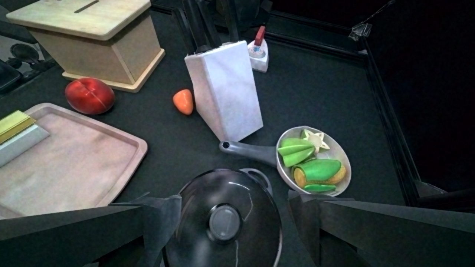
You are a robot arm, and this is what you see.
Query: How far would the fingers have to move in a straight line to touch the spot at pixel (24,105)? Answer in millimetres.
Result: 430 mm.
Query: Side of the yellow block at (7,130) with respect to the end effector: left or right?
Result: Left.
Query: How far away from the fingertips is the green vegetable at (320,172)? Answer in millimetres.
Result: 176 mm.
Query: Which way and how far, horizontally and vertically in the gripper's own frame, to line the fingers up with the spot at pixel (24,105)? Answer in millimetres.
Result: Left: 374 mm; up: 65 mm.
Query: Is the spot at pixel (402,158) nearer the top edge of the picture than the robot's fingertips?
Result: Yes.
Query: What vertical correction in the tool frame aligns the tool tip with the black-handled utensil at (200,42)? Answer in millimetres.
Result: Up: 133 mm.
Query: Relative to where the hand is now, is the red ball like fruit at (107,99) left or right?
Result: Left.
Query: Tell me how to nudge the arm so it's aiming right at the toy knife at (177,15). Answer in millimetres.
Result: Left: 74 mm; up: 171 mm.
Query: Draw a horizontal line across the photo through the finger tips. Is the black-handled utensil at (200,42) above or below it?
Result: Above.
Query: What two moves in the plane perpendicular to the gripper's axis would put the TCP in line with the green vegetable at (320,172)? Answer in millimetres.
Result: Right: 116 mm; down: 31 mm.
